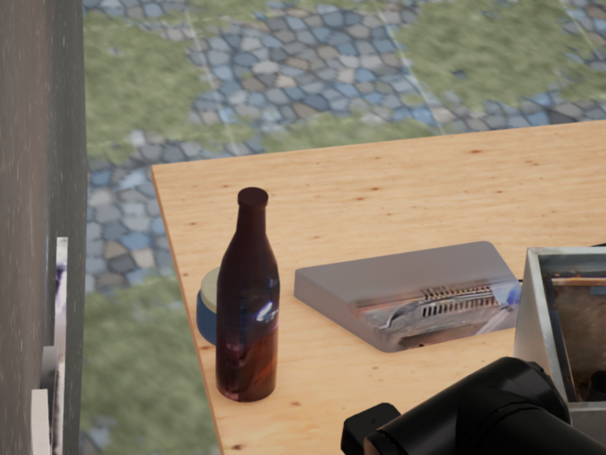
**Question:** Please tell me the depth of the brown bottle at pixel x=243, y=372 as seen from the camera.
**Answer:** ~1.63 m.

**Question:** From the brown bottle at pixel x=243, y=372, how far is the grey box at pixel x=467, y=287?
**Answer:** ~0.28 m.

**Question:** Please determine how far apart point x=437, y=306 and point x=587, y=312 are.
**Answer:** ~0.20 m.

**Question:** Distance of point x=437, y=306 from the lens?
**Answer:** ~1.73 m.

